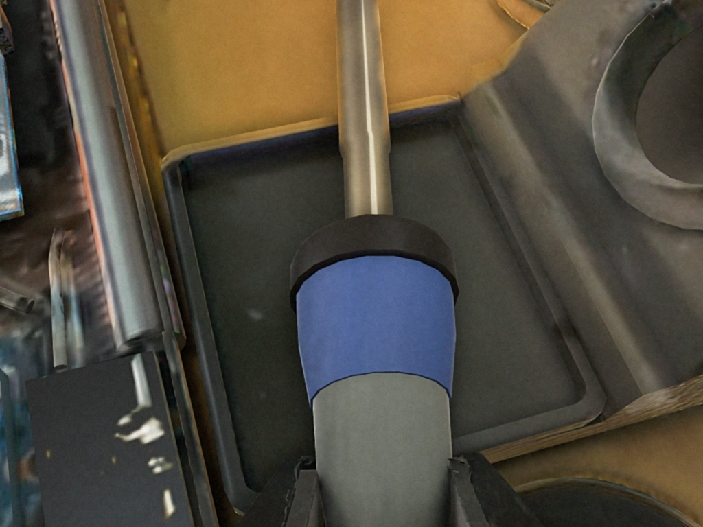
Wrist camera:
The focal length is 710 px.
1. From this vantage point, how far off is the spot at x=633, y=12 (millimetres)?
121 mm or so.
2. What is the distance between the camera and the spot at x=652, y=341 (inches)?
The camera is 4.3 in from the spot at x=652, y=341.
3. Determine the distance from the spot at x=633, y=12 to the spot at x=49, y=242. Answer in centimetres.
Somewhere around 11.2 cm.
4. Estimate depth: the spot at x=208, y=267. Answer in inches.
Approximately 5.1 in.
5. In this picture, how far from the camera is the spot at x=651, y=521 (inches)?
It's roughly 4.2 in from the lens.
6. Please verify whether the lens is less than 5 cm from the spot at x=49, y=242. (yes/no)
No.
